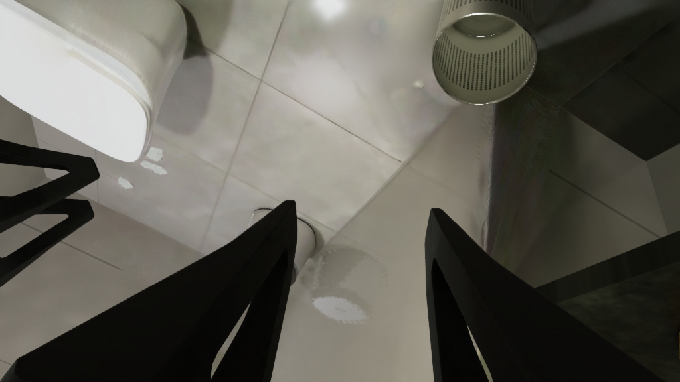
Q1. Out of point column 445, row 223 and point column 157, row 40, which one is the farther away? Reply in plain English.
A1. Measured from the camera, the farther of point column 445, row 223 and point column 157, row 40 is point column 157, row 40.

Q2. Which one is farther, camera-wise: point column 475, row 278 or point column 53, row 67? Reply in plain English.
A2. Between point column 53, row 67 and point column 475, row 278, the one that lies farther from the camera is point column 53, row 67.

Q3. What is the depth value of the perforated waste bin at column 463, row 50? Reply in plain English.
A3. From the viewpoint of this photo, the perforated waste bin at column 463, row 50 is 0.985 metres away.

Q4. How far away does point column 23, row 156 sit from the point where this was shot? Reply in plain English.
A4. Point column 23, row 156 lies at roughly 0.222 metres from the camera.

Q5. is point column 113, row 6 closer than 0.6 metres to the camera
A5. no

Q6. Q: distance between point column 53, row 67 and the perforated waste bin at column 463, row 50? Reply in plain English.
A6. The distance separating point column 53, row 67 and the perforated waste bin at column 463, row 50 is roughly 1.025 metres.

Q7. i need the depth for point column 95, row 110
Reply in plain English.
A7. Point column 95, row 110 sits 1.052 metres from the camera.

